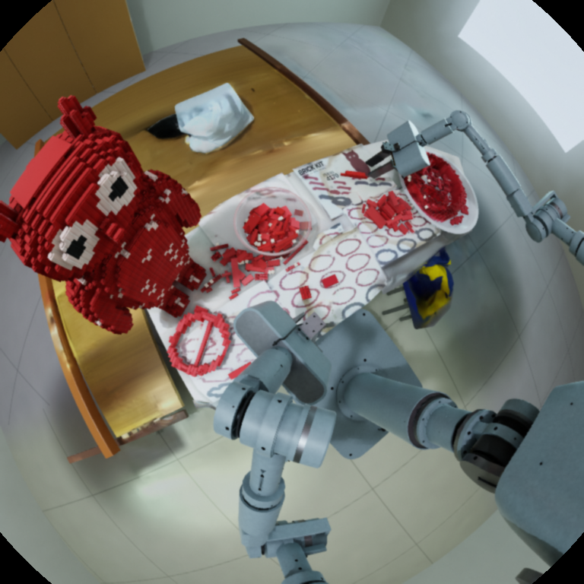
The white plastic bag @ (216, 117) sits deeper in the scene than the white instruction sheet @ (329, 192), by 9.5 in.
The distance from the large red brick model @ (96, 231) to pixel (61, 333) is 40.3 in.
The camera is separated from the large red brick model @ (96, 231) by 8.6 in.
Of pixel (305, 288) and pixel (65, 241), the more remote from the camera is pixel (305, 288).
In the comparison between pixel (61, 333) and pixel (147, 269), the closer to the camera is pixel (147, 269).
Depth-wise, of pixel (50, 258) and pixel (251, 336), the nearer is pixel (50, 258).
